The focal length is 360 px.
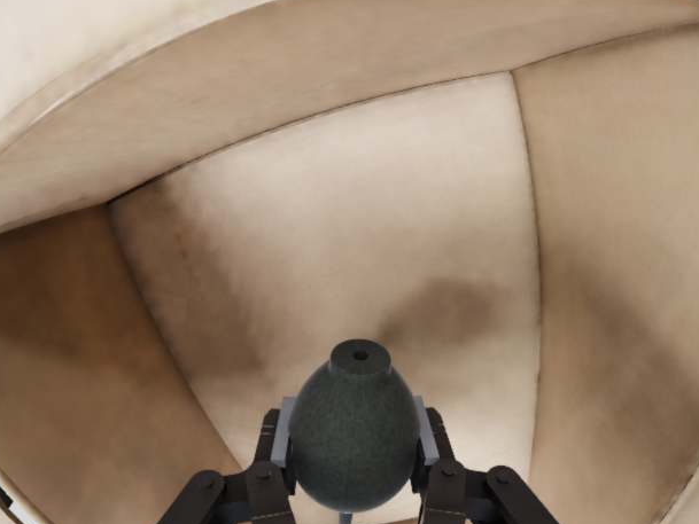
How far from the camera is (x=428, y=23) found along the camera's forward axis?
4.9cm

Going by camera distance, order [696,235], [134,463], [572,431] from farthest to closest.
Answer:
[572,431] > [134,463] > [696,235]

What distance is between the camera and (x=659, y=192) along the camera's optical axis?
7.6 centimetres

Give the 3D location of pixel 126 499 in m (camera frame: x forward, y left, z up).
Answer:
(0.108, 0.093, -0.098)

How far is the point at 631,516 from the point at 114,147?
0.712 ft

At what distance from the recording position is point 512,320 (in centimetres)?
18.5

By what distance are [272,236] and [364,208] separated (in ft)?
0.145

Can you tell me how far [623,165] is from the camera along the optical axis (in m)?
0.090

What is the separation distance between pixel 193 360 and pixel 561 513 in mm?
250

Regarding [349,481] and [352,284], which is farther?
[352,284]

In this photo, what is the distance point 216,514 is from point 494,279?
0.530ft

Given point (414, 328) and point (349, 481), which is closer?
point (349, 481)

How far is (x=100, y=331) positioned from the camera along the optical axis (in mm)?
132

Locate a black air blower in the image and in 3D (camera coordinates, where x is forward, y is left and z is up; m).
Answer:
(371, 407), at (0.106, -0.007, -0.045)

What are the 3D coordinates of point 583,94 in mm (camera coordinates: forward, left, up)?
(98, -80, 58)

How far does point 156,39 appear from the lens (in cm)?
2.9

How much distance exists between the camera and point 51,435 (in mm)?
86

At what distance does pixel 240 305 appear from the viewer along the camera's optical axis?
176 mm
